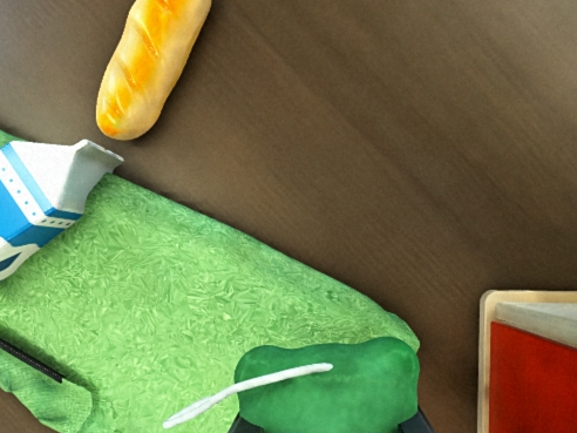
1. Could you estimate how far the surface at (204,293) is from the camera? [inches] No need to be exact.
9 in
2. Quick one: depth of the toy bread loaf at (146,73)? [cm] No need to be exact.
24 cm
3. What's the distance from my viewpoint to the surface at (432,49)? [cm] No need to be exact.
25 cm
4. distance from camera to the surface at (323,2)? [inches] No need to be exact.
10 in
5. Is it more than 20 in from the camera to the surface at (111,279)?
No
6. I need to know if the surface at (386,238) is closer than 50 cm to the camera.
Yes
